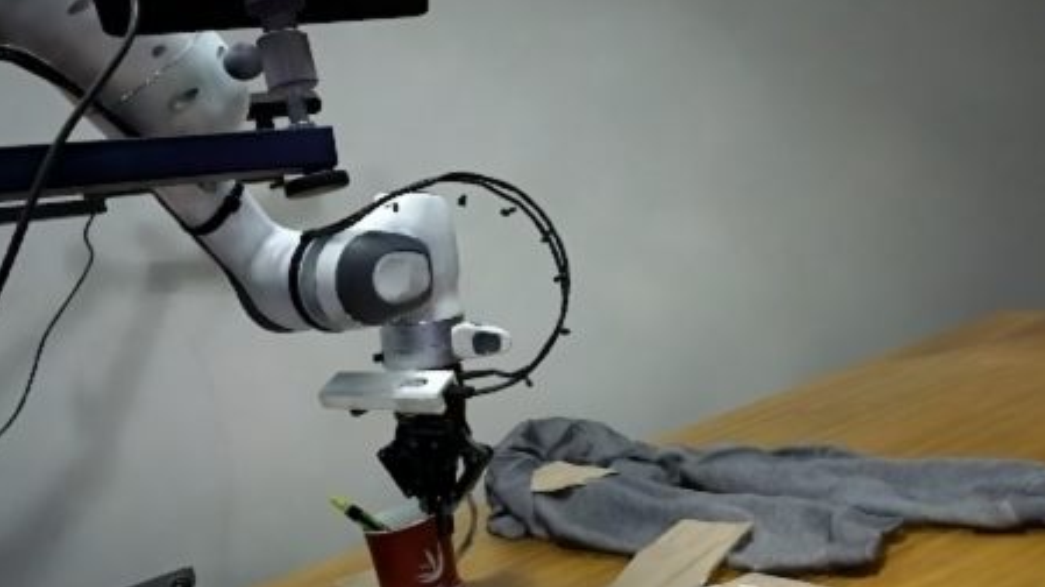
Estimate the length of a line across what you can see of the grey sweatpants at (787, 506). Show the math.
Actual size ≈ 64.5 cm
Endpoints: (484, 479), (1026, 528)
Size in the image = √((1026 - 484)² + (528 - 479)²) = 544 px
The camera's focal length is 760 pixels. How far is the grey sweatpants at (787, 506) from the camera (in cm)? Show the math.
Distance = focal length × actual size / size in the image = 760 × 64.5 / 544 = 90.1 cm
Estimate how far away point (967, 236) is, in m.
1.824
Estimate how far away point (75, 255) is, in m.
1.160
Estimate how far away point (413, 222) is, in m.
0.743
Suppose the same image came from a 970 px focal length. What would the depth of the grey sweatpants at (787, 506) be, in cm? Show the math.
Distance = focal length × actual size / size in the image = 970 × 64.5 / 544 = 115.0 cm
